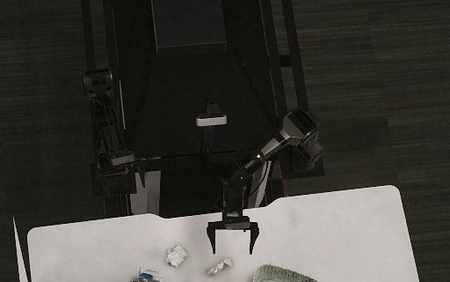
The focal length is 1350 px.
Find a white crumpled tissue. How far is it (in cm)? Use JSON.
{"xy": [175, 256], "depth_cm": 421.2}
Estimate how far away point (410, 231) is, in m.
5.120
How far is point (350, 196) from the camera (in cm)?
435.4
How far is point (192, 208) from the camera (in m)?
4.804
